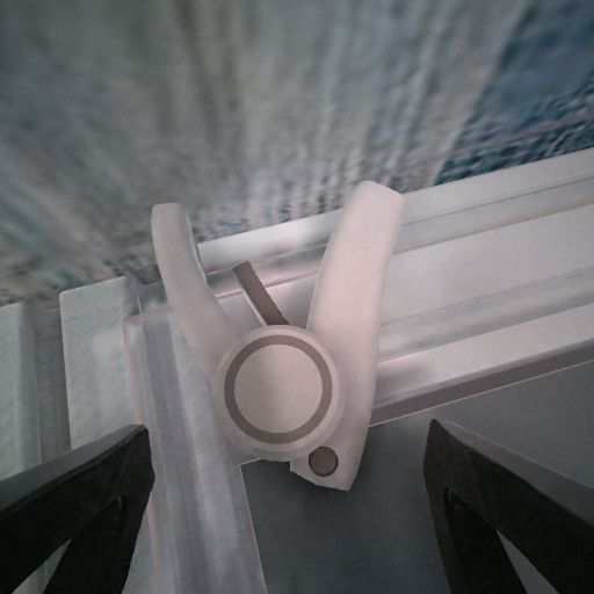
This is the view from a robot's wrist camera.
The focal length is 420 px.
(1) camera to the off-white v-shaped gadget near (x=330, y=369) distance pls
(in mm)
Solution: Roughly 80 mm from the viewpoint.
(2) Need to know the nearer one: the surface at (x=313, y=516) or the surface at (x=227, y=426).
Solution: It's the surface at (x=227, y=426).
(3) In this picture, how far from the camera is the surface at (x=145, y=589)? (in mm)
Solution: The surface at (x=145, y=589) sits about 94 mm away.
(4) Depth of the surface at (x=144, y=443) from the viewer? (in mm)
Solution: Roughly 81 mm from the viewpoint.
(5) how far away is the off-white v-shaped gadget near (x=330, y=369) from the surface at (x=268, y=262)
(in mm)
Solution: Around 60 mm.
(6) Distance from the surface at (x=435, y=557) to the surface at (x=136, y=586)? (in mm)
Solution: That's roughly 68 mm.
